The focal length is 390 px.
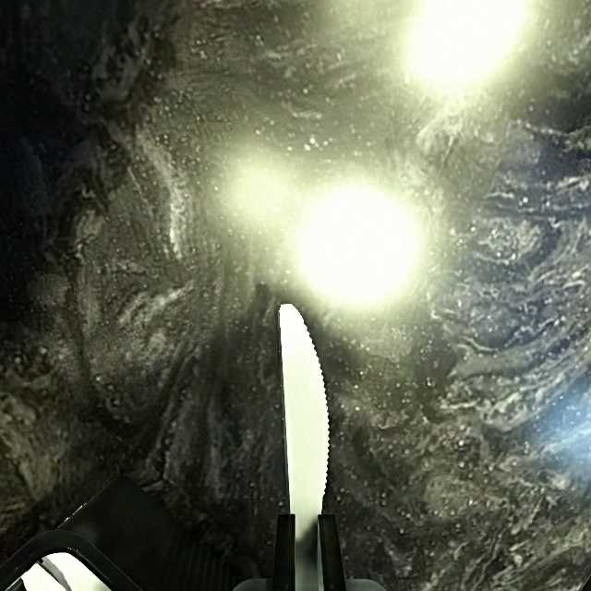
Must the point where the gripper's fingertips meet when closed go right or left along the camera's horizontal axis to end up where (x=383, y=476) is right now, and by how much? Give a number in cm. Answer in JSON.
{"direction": "right", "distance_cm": 5.1}

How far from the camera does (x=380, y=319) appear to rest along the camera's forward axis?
231 mm

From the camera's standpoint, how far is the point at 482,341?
9.16 inches

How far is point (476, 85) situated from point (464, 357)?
154 mm

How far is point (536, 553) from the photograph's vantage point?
0.823 ft

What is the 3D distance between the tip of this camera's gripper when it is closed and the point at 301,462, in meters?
0.030

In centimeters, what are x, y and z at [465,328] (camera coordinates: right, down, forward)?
(10.1, 1.9, 23.2)

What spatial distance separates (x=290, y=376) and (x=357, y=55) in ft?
0.587

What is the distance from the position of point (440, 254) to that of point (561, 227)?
0.071 meters

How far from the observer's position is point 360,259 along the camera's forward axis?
8.92 inches

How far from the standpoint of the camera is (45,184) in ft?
0.726

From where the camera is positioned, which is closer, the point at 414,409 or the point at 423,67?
the point at 423,67

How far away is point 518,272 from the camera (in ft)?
0.746

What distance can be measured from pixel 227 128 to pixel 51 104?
0.098 metres

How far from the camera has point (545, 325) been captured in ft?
0.760

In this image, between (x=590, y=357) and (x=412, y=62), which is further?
(x=590, y=357)

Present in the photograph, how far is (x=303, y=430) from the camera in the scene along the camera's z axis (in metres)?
0.140

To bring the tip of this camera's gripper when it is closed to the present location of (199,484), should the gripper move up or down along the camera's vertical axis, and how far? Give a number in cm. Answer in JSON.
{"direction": "down", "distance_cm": 2.8}

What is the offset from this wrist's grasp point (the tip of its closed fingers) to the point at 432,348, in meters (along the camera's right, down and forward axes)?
(0.078, -0.058, 0.088)

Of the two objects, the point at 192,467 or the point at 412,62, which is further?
the point at 192,467

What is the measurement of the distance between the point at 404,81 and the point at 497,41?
2.12 inches

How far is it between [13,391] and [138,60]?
0.207m

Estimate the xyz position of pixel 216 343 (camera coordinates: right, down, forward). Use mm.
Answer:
(-47, 28, 233)

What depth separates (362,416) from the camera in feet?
0.784

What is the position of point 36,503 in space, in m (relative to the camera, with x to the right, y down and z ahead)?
(-0.163, 0.131, 0.247)
